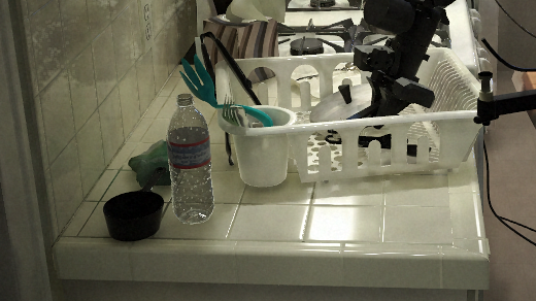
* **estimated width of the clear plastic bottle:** 0.06 meters
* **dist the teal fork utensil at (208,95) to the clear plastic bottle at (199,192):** 0.18 meters
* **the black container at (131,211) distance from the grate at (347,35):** 0.90 meters
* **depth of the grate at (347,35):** 2.17 meters
